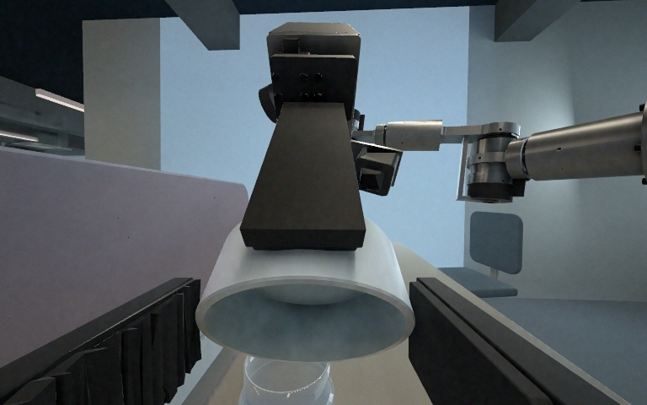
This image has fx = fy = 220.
In the real scene, point (x=11, y=389) and point (x=192, y=246) are separated by 26 cm, point to point.
The range from the camera to point (x=11, y=389) is 3 cm.
Seen from the camera, point (x=506, y=215) lies at a depth of 153 cm.
The additional distance from the camera to point (x=192, y=246), beyond point (x=93, y=177), is 11 cm.
